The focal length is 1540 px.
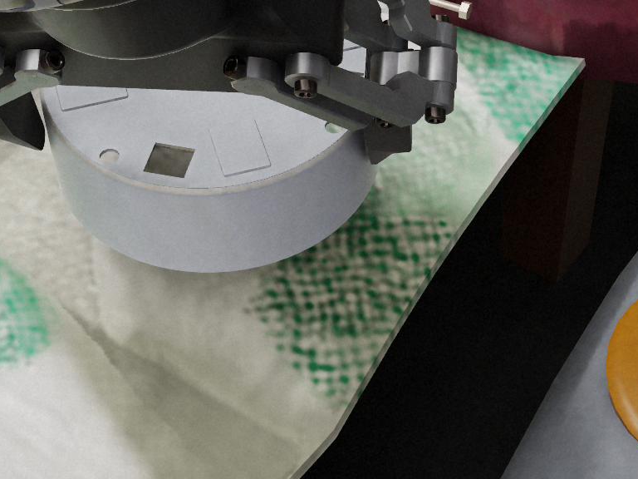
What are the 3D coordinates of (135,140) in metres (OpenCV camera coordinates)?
(-0.052, -0.028, 0.441)

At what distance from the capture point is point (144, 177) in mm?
431

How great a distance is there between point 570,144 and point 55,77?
51.3cm

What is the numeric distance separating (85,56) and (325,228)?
11.6 centimetres

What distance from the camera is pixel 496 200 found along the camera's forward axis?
3.192ft

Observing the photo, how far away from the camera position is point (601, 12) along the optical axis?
576 millimetres

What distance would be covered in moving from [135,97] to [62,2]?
226mm

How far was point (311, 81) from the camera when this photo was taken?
354 mm

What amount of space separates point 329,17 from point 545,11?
235 mm

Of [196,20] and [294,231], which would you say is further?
[294,231]

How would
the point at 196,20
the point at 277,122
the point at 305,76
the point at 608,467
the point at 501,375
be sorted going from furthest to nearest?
the point at 501,375
the point at 608,467
the point at 277,122
the point at 305,76
the point at 196,20

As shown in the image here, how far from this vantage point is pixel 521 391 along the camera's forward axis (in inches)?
34.43

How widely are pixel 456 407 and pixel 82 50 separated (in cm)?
56.8

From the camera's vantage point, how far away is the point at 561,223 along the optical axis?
34.88 inches

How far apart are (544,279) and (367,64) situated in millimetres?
543

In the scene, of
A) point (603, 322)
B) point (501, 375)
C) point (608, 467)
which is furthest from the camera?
point (501, 375)

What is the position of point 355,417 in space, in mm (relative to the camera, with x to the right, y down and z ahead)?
(20, 100, 866)

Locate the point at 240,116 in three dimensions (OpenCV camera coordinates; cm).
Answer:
(-2.3, -3.6, 44.6)

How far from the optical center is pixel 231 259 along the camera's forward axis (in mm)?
450

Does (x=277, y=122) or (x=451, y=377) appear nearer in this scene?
(x=277, y=122)

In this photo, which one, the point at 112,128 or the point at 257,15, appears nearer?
the point at 257,15

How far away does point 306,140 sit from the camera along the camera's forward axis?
1.440ft

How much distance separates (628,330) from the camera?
0.568 meters
